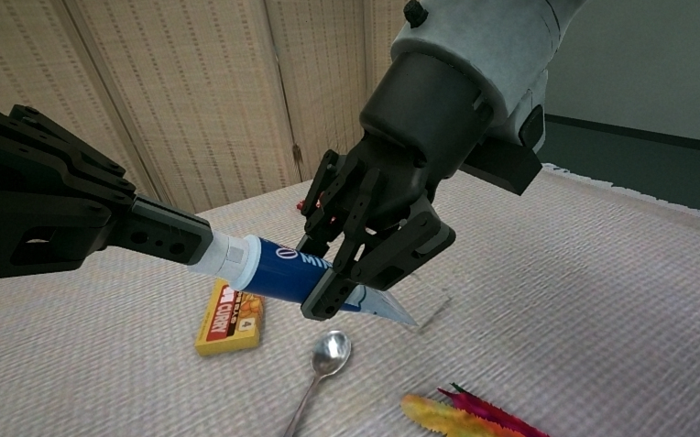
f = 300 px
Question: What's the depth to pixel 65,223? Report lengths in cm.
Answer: 9.7

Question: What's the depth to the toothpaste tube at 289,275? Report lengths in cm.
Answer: 18.6

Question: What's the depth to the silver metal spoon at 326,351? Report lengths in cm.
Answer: 34.3

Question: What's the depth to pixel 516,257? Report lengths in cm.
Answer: 45.3

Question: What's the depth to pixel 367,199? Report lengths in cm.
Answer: 18.2

